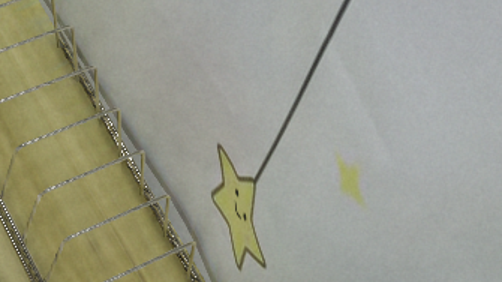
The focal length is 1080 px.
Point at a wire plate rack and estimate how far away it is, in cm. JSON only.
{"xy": [63, 45], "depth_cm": 88.5}
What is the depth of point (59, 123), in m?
0.854
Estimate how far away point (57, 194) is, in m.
0.825
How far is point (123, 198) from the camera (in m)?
0.833
